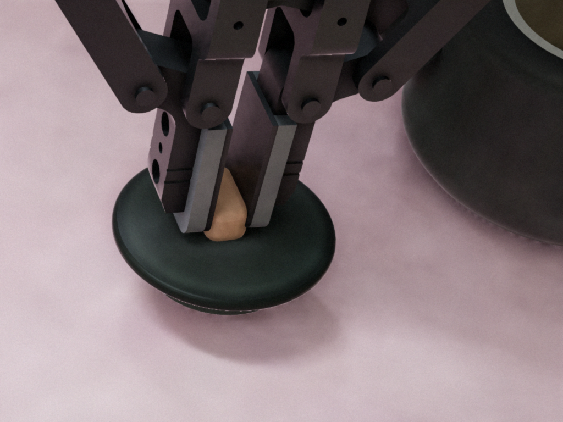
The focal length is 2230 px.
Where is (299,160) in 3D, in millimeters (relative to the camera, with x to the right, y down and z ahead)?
(5, -13, 577)

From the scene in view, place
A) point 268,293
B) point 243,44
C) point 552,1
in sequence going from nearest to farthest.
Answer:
point 243,44, point 268,293, point 552,1

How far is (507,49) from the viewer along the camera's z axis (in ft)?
2.062

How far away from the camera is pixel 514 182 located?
634 millimetres

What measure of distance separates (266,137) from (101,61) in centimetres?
5.7

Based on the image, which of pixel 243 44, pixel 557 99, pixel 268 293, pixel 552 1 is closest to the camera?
pixel 243 44

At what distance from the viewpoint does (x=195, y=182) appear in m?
0.566

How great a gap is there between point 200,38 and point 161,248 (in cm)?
7.0

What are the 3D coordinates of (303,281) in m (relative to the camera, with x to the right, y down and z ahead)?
(0.006, 0.018, 0.581)

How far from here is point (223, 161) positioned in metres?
0.563

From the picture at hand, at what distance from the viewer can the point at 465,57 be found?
635 mm

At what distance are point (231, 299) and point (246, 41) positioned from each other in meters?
0.076

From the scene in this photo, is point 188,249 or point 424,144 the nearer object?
point 188,249

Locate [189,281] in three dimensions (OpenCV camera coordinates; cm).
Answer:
(-2.4, 1.8, 57.4)

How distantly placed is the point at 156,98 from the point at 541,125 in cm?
13.3

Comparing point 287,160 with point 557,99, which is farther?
point 557,99

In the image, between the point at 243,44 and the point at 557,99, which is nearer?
the point at 243,44

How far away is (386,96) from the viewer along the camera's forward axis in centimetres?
56.4

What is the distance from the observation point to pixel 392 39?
21.82 inches

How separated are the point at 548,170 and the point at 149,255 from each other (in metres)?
0.123

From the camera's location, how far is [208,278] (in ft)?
1.886

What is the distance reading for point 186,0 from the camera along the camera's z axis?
0.541 metres

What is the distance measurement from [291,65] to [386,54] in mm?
24
